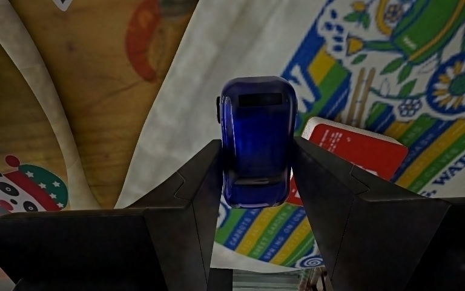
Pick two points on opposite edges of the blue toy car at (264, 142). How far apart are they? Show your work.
Real size ≈ 2.9 cm
Edge pixels: (222, 142), (292, 142)
Apparent size = 292 - 222 = 70 px
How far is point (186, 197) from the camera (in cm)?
6.2
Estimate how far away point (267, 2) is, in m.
0.141
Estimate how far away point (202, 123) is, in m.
0.177
